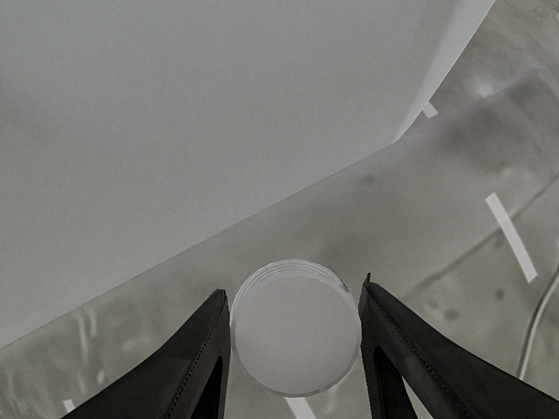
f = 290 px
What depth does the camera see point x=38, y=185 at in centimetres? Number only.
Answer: 13.6
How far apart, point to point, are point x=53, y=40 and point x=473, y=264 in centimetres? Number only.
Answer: 44.3
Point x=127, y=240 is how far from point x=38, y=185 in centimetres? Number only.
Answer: 13.4
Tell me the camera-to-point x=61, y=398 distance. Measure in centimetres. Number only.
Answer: 32.0
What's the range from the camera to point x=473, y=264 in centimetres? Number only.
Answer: 31.8
